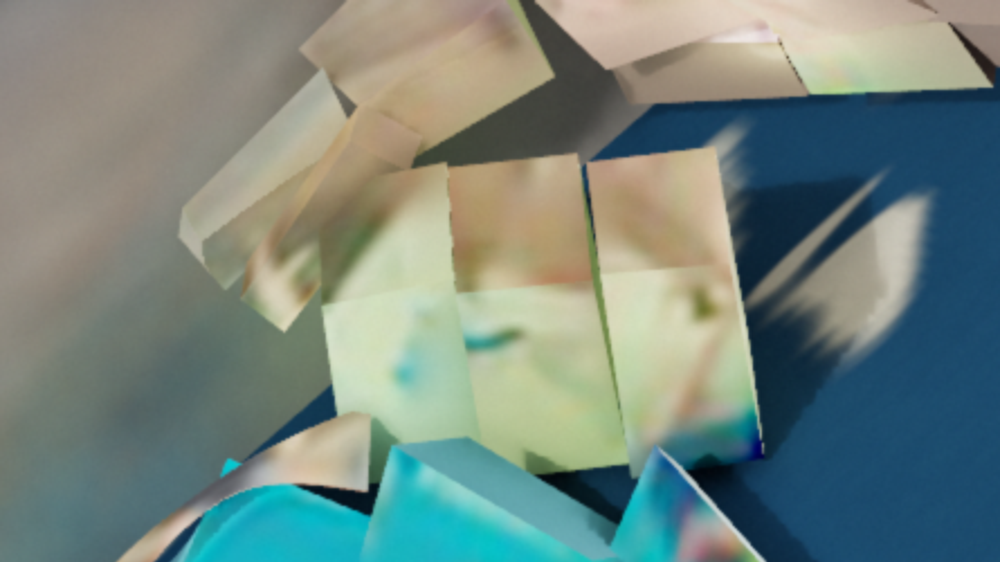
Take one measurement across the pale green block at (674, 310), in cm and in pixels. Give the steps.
True size ≈ 10.0 cm
Edges: (651, 155), (698, 467)
Size in pixels = √((698 - 651)² + (467 - 155)²) = 316 px
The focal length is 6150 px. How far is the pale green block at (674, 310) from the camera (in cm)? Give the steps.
Distance = focal length · true size / size in pixels = 6150 · 10.0 / 316 = 194.6 cm
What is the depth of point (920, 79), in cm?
202.9
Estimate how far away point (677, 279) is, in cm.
190.2
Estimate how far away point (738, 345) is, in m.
1.924
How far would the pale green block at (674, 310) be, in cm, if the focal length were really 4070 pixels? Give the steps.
Distance = focal length · true size / size in pixels = 4070 · 10.0 / 316 = 128.8 cm
